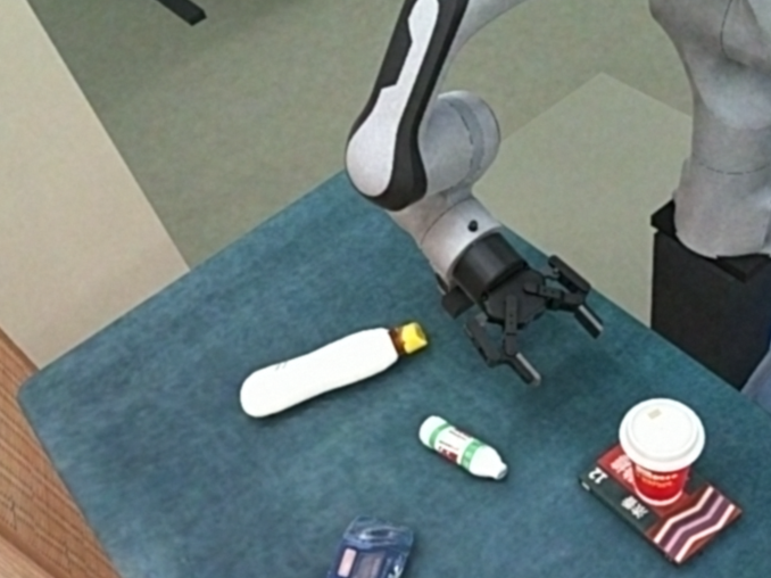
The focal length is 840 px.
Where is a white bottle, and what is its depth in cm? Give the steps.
Position in the image: (354, 353)
Opposite edges: (241, 401), (403, 339)
Span in the image = √((403 − 241)² + (401 − 339)²) = 173 px
Physical span ≈ 23.1 cm
Distance from the camera = focal length × physical span / span in the image = 840 × 23.1 / 173 = 112.2 cm
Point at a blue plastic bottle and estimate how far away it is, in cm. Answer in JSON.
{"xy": [376, 575], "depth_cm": 93.5}
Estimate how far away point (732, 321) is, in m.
1.250
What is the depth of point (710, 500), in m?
0.961
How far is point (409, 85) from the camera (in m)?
0.790
